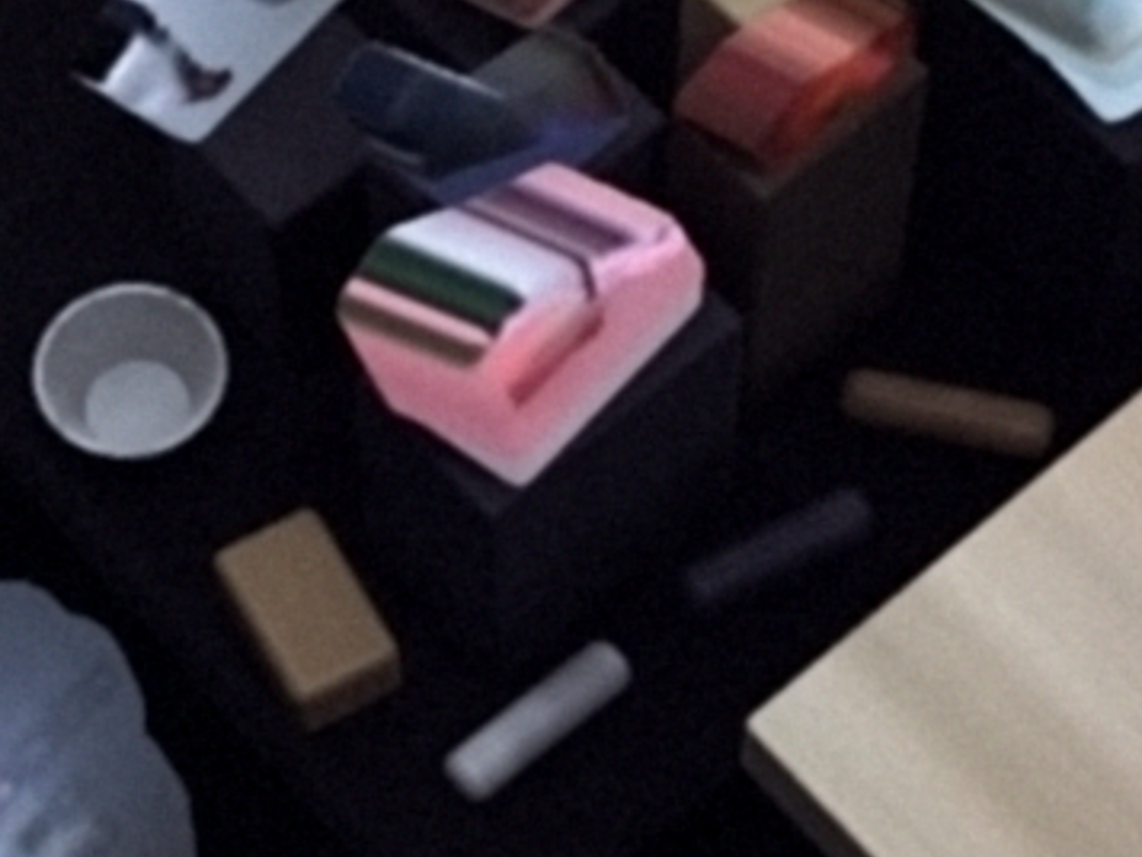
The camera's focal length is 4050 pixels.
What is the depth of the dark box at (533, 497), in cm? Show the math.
Physical size: about 15.7 cm
Opposite edges: (371, 541), (731, 445)
Size in the image = sqrt((731 - 371)^2 + (541 - 445)^2) = 373 px
Distance from the camera = focal length * physical size / size in the image = 4050 * 15.7 / 373 = 170.5 cm
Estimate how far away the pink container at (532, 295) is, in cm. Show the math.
Physical size: about 11.9 cm
Opposite edges: (401, 412), (620, 193)
Size in the image = sqrt((620 - 401)^2 + (412 - 193)^2) = 310 px
Distance from the camera = focal length * physical size / size in the image = 4050 * 11.9 / 310 = 155.5 cm
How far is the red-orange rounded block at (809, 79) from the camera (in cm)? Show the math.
Physical size: about 5.3 cm
Opposite edges: (761, 18), (845, 124)
Size in the image = sqrt((845 - 761)^2 + (124 - 18)^2) = 135 px
Distance from the camera = focal length * physical size / size in the image = 4050 * 5.3 / 135 = 159.0 cm
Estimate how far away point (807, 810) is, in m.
1.388
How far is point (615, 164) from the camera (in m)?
1.638
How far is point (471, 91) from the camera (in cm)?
154.2
